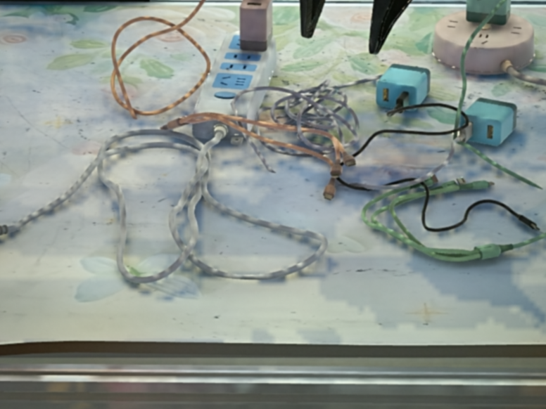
Question: depth of the orange charging cable at <160, 20>
Answer: 3.30 meters or so.

Question: I'm checking: the power strip cord at <205, 160> further than 6 meters from the camera? Return a boolean.
Answer: false

Question: Does the gray charging cable at <320, 88> lie beyond 1.6 meters of the camera? Return a boolean.
Answer: true

Question: How far off is the black charging cable at <530, 225> from whoever took this picture?
Answer: 3.08 meters or so.

